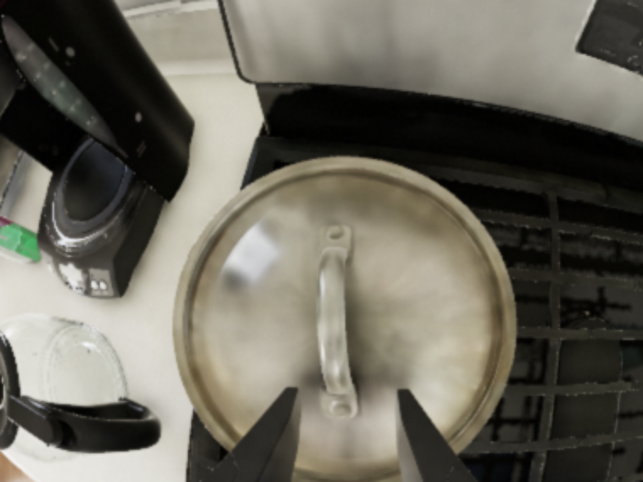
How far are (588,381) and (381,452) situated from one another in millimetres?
253

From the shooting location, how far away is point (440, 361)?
16.6 cm

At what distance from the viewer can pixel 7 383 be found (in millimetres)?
190

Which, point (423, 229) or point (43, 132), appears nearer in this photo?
point (423, 229)

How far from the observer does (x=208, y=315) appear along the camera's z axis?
0.639 ft

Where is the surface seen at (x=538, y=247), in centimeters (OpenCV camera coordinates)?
(22.3, 0.8, 31.4)

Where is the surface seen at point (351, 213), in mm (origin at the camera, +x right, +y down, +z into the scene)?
(17, -15, 197)

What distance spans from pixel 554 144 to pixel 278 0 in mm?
275

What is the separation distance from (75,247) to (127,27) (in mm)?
226

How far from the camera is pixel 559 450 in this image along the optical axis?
244 mm

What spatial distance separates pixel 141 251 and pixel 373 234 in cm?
27.7

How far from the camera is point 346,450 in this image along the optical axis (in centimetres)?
16.2

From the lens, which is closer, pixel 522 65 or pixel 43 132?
pixel 522 65

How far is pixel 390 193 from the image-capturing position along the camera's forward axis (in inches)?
8.08

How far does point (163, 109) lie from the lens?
33.1cm

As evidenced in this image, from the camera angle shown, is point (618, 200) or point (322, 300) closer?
point (322, 300)

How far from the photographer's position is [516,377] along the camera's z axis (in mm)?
297
